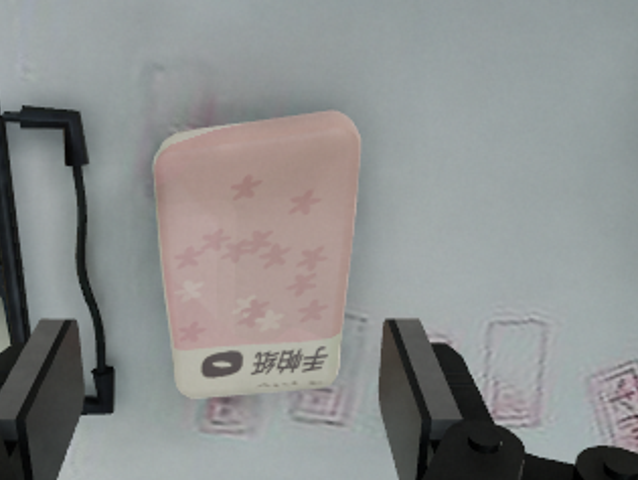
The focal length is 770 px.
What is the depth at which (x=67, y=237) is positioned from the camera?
22.1 cm

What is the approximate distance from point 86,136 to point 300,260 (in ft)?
0.231

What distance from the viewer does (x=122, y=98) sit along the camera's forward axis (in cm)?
21.0

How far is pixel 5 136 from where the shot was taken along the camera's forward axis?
20.7cm

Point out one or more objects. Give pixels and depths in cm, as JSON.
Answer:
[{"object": "pink tissue pack", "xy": [298, 183], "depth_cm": 19.5}]

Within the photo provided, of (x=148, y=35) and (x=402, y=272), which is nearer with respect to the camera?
(x=148, y=35)

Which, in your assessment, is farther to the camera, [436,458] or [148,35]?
[148,35]

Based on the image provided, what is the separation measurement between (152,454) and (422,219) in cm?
11.5

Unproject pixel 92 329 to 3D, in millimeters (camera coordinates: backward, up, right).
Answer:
(-231, -27, -70)

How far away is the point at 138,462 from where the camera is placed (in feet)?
0.814

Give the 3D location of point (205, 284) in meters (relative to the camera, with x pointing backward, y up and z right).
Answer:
(-0.203, -0.012, -0.030)

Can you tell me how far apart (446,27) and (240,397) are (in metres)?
0.127

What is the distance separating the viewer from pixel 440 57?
215 millimetres

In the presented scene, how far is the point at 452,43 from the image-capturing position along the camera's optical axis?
0.214 metres

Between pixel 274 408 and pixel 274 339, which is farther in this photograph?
pixel 274 408

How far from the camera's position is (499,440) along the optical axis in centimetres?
11.7

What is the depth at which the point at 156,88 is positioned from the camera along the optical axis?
0.688 ft

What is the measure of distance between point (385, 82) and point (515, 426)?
121 mm
